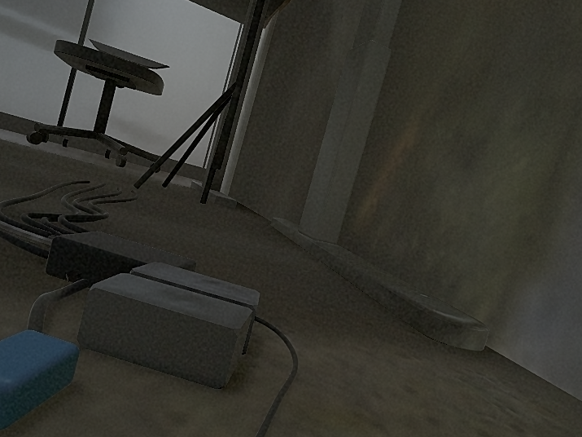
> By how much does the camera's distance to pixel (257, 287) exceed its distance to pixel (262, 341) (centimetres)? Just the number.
12.6
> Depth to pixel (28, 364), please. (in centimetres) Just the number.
13.2
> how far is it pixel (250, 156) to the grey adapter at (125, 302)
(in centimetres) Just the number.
135.6
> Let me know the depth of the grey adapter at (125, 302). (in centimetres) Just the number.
18.2
